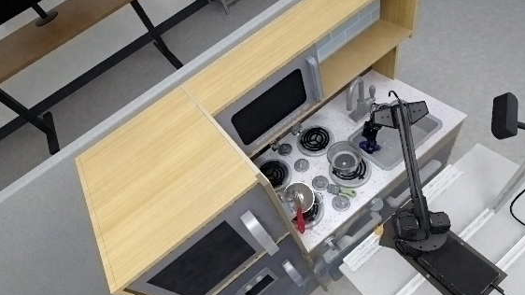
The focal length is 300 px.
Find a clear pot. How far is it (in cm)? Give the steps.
Location: (341, 156)
Opposite edges: (332, 143), (356, 167)
Span in the image = sqrt((356 - 332)**2 + (167 - 143)**2) = 34 px
Physical span ~ 11.1 cm
Depth = focal length * physical span / span in the image = 300 * 11.1 / 34 = 97.9 cm
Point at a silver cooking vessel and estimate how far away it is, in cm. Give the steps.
Location: (308, 197)
Opposite edges: (289, 184), (311, 206)
Span in the image = sqrt((311 - 289)**2 + (206 - 184)**2) = 31 px
Physical span ~ 9.6 cm
Depth = focal length * physical span / span in the image = 300 * 9.6 / 31 = 92.9 cm
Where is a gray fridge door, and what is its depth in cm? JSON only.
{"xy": [288, 286], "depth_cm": 100.2}
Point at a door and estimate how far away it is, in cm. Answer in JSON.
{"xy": [192, 271], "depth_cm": 58.8}
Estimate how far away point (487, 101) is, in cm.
162.5
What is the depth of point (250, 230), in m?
0.56
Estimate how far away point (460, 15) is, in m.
2.06
